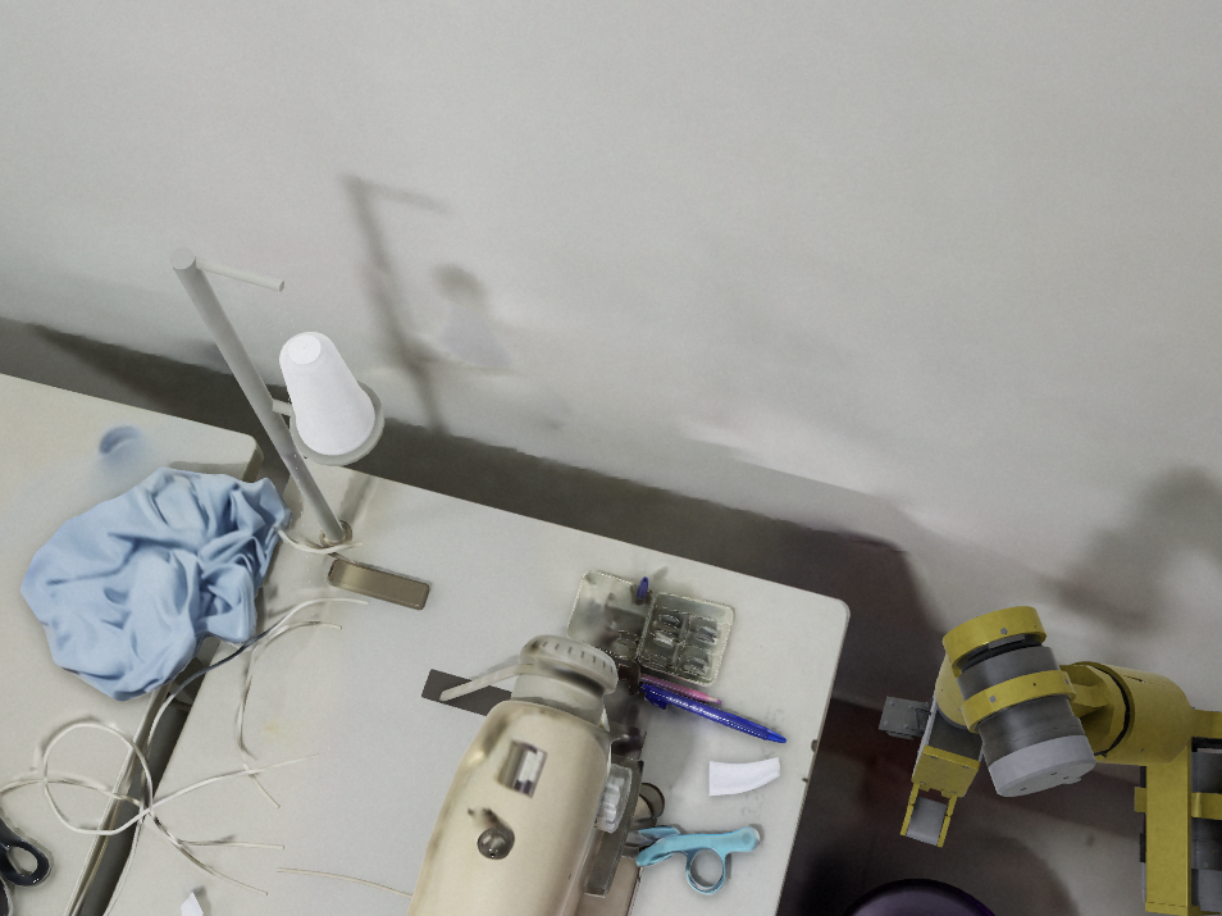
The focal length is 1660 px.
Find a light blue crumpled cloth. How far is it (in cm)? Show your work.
Pixel: (147, 555)
Edges: (46, 633), (291, 513)
Span in the image = sqrt((291 - 46)^2 + (633 - 513)^2) = 273 px
Real span: about 25.3 cm
Distance from the camera = focal length * real span / span in the image = 1660 * 25.3 / 273 = 153.8 cm
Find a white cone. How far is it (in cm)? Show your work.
Pixel: (320, 370)
Edges: (292, 401), (357, 384)
Span in the image = sqrt((357 - 292)^2 + (401 - 384)^2) = 67 px
Real span: about 5.2 cm
Distance from the camera = focal length * real span / span in the image = 1660 * 5.2 / 67 = 128.8 cm
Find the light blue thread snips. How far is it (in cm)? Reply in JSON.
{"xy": [635, 839], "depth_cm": 146.4}
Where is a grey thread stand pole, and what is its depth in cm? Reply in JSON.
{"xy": [263, 404], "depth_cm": 132.4}
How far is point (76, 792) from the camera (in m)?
1.520
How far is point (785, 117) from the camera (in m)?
1.140
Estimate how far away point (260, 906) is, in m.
1.464
